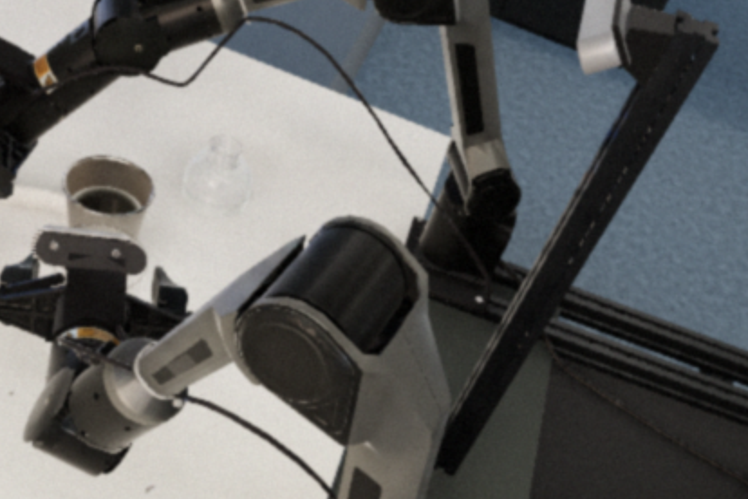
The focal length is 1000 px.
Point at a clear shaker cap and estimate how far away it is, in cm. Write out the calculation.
Location: (206, 192)
Endpoints: (216, 135), (216, 218)
Apparent span = 218 − 135 = 83 px
Real span ≈ 9.5 cm
Distance = focal length × real span ÷ apparent span = 1000 × 9.5 ÷ 83 = 114.5 cm
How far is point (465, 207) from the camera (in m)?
1.09
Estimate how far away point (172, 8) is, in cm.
86.7
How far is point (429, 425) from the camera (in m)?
0.52
